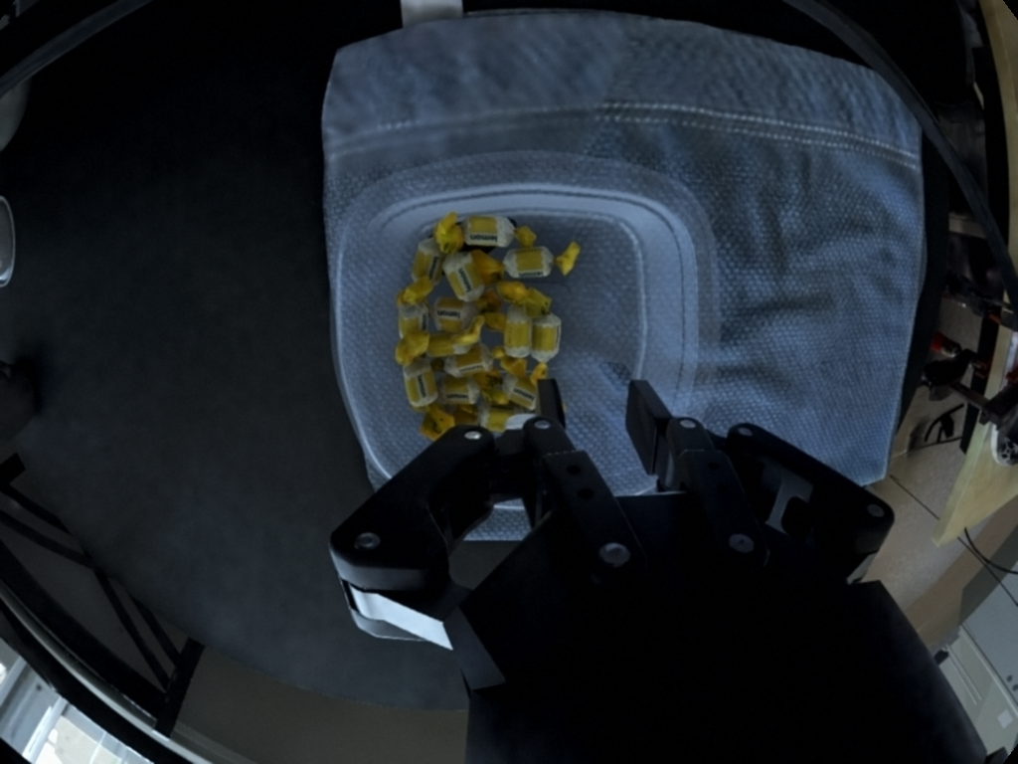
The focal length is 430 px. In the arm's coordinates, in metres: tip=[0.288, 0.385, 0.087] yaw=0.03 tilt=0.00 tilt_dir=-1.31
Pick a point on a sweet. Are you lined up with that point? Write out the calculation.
Sweet: pixel (514, 258)
Where the gripper would land: (567, 344)
Gap right in the picture ≈ -0.030 m
Gap up in the picture ≈ 0.049 m
Picture right, in the arm's axes = (cos(yaw), sin(yaw)) = (cos(0.03), sin(0.03)) = (1.000, 0.030)
Picture up, in the arm's axes = (-sin(yaw), cos(yaw)) = (-0.030, 1.000)
Move = gap right · picture right + gap up · picture up = -0.030 · (1.000, 0.030) + 0.049 · (-0.030, 1.000) = (-0.031, 0.048) m
New position = tip + move = (0.288, 0.385) + (-0.031, 0.048) = (0.257, 0.433) m
Distance to move = √((-0.031)² + 0.048²) = 0.057 m
Lined up (within 0.02 m)? 0.057 ≥ 0.02, so no
